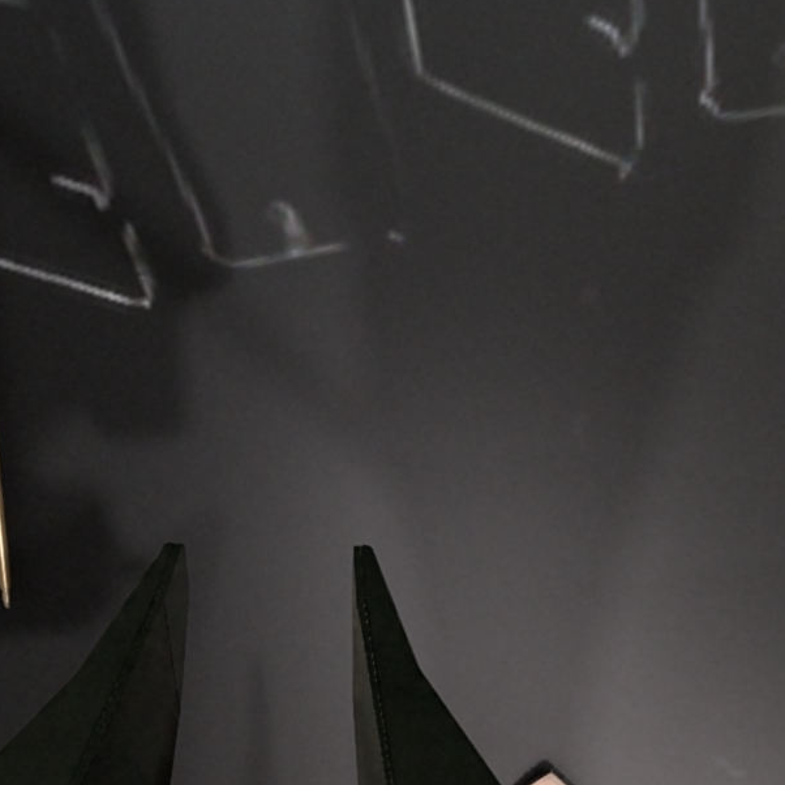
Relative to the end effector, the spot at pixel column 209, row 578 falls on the left.
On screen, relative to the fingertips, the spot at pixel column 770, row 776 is lower.
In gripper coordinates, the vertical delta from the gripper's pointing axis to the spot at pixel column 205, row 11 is 3.8 inches up.
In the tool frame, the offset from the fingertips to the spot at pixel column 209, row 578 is 0.9 inches to the left, 1.4 inches down and 2.0 inches forward.
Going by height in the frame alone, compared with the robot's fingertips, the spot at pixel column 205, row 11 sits higher.
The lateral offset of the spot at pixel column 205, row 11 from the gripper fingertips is 0.5 inches to the left.
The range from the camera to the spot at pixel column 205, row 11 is 4.4 inches.
